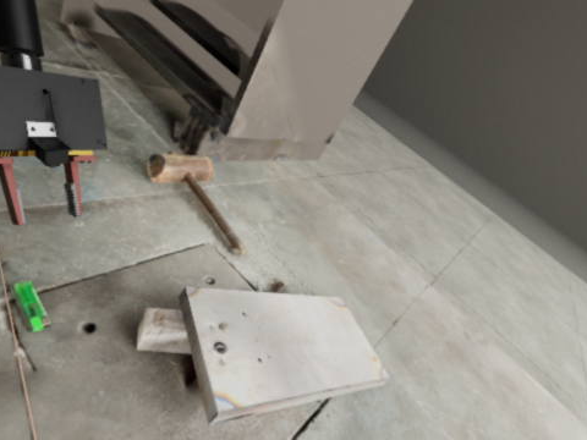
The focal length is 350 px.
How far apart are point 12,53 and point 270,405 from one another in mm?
525

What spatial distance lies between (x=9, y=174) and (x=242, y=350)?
1.178 ft

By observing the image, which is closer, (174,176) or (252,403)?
(252,403)

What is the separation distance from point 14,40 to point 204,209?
0.48m

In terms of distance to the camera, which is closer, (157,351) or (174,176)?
(157,351)

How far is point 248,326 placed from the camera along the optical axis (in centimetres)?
57.5

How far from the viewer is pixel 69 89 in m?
0.45

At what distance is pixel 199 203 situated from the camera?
86.0 cm

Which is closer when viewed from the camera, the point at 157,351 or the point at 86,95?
the point at 86,95

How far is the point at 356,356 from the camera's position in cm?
67.5

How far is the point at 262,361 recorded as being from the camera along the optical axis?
0.54 metres

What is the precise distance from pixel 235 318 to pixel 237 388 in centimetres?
11.7

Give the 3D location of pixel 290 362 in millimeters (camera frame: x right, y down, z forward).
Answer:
(-4, 229, 566)

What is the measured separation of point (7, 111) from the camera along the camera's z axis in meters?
0.41

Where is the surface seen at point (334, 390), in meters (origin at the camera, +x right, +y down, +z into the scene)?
(0.068, 0.281, 0.574)

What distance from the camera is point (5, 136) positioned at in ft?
1.33

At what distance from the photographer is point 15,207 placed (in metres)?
0.43

